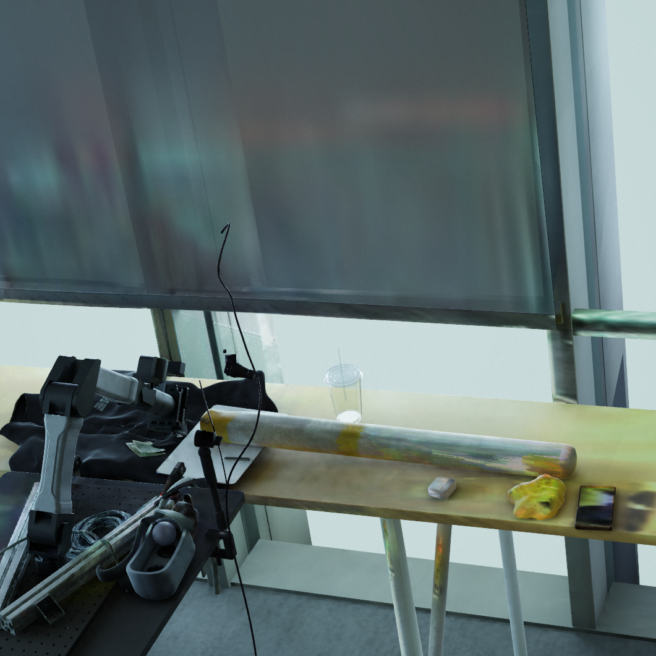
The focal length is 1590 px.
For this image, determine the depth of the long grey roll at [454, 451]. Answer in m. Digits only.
3.40
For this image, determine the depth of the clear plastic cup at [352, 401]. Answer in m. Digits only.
3.63
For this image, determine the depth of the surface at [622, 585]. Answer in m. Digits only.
4.10
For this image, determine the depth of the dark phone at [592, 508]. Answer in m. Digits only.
3.23
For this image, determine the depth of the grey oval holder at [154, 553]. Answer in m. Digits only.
3.20
